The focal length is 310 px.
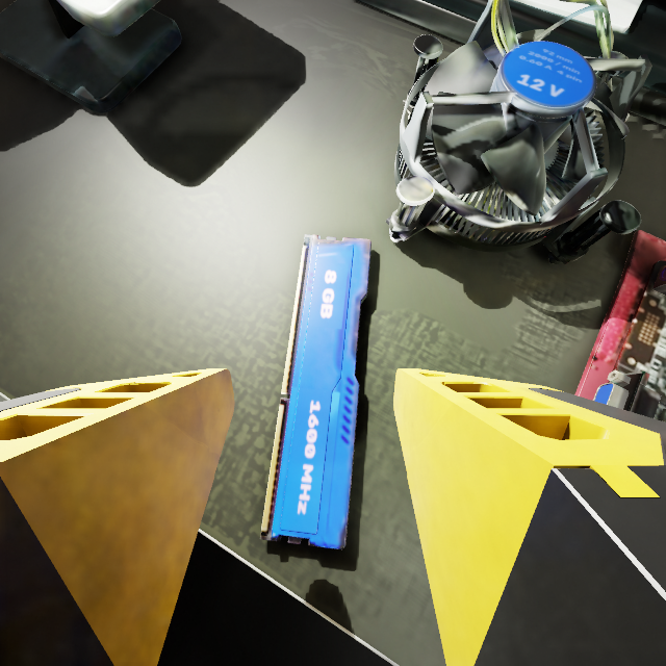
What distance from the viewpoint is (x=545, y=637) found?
0.103 feet

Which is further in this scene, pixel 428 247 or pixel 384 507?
pixel 428 247

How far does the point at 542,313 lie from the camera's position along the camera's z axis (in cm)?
14.5

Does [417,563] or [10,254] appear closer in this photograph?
[417,563]

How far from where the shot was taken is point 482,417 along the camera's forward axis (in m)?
0.045

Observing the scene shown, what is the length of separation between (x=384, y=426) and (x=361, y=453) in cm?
1.5

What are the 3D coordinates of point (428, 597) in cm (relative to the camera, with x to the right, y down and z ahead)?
(3.6, 10.1, 11.8)

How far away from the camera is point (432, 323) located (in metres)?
0.145

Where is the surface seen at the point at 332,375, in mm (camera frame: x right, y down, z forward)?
(0, 18, 132)

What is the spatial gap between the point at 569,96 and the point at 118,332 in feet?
0.669

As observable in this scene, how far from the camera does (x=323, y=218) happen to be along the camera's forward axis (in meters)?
0.161

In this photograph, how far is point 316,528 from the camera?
0.118 m

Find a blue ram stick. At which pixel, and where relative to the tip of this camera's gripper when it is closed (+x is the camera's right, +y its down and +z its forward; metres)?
(311, 429), offset (-0.003, 0.023, 0.033)

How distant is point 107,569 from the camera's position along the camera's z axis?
0.149 feet

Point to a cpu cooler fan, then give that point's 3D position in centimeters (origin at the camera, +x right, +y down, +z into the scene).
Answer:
(538, 177), at (7.8, -5.9, 11.8)

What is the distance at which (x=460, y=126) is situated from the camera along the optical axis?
11.6 centimetres

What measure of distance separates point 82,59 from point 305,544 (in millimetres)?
283

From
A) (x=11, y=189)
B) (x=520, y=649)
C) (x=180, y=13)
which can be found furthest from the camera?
(x=180, y=13)

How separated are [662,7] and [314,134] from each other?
18.9 centimetres
